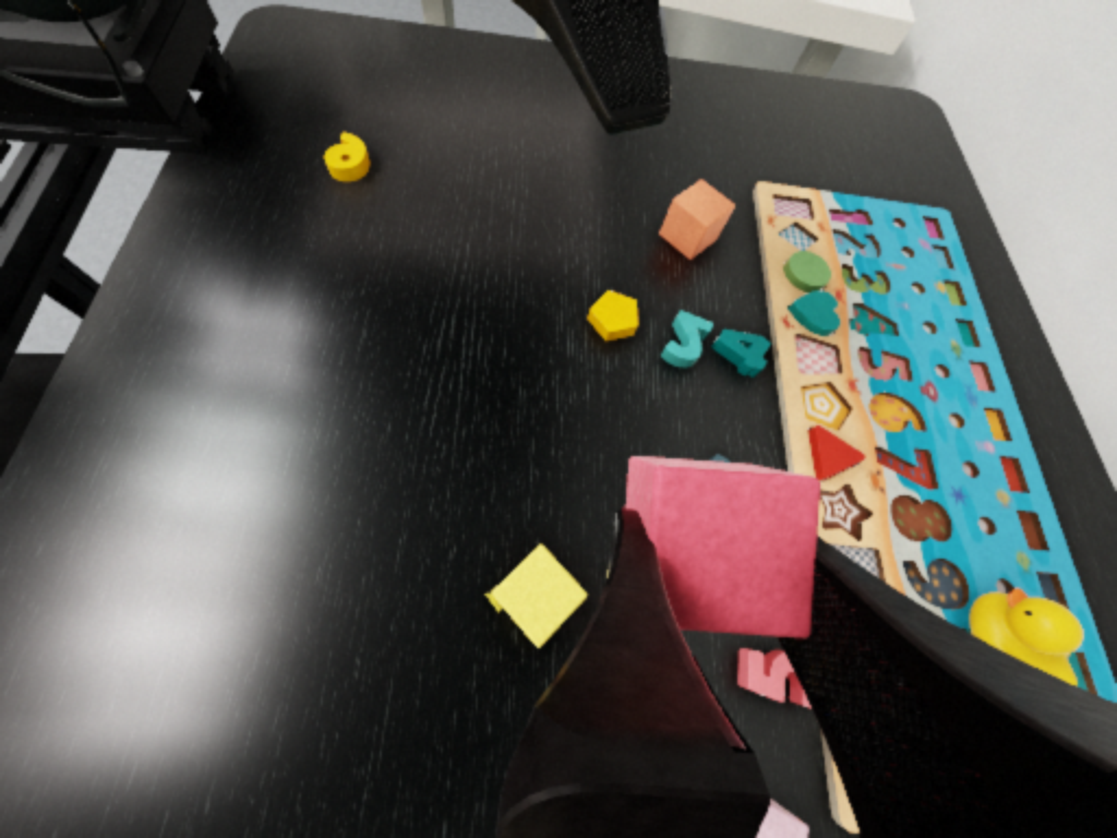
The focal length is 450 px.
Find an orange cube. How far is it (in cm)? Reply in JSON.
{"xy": [707, 206], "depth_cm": 33.5}
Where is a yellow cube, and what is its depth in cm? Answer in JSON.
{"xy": [535, 601], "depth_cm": 22.0}
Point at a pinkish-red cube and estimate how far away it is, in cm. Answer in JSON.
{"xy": [753, 553], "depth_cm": 9.7}
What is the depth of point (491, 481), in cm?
27.5
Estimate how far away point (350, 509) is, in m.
0.261
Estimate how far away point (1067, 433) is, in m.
0.333
